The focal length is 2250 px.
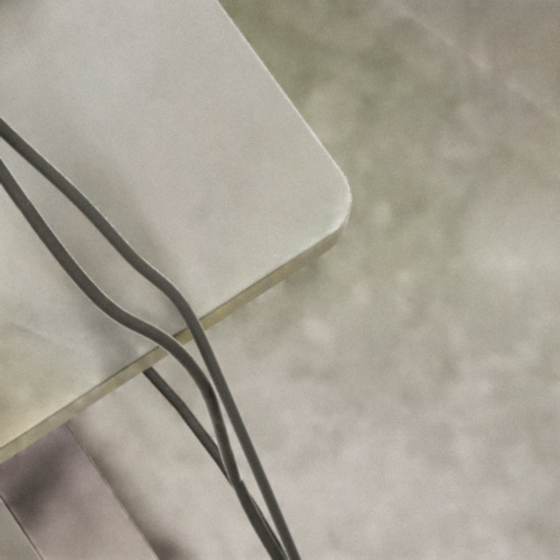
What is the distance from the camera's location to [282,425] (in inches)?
58.17

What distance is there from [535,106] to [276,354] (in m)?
0.253

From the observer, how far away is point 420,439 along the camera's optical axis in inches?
58.23

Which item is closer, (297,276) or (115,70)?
(115,70)

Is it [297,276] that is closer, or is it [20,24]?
[20,24]

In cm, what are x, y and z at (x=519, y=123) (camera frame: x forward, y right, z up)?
(154.6, 16.5, 10.7)

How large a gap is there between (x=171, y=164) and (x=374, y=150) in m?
0.784

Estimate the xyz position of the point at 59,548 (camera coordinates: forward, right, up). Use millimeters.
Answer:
(1362, -134, -162)

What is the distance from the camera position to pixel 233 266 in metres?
0.751

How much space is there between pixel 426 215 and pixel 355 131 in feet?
0.251

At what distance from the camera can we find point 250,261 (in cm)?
75.2

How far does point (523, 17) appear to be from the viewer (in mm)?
1569

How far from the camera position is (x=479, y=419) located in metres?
1.485

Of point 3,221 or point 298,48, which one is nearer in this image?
point 3,221

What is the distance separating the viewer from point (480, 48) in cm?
156.1

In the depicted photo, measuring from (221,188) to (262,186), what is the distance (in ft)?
0.045

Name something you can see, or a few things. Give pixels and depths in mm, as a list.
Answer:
- cords (166, 341): 729 mm

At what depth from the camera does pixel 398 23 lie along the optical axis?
156.3cm
